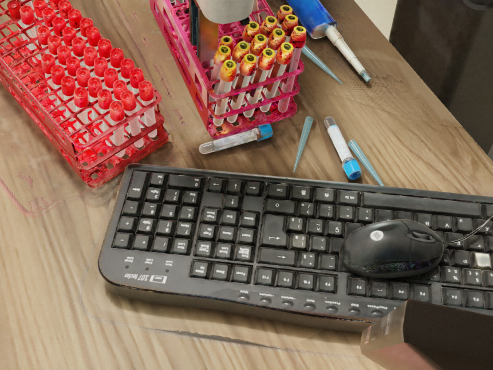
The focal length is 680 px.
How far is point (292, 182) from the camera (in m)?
0.695
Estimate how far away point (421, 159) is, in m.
0.733
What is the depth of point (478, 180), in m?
0.717
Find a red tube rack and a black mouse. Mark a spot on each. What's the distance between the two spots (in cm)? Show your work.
Red tube rack: at (16, 72), depth ≈ 80.9 cm
Black mouse: at (387, 246), depth ≈ 61.0 cm
Difference across the image ≈ 44.3 cm
Depth difference = 80.9 - 61.0 = 19.9 cm
Straight-line distance = √(difference across the image² + depth difference²) = √(44.3² + 19.9²) = 48.6 cm
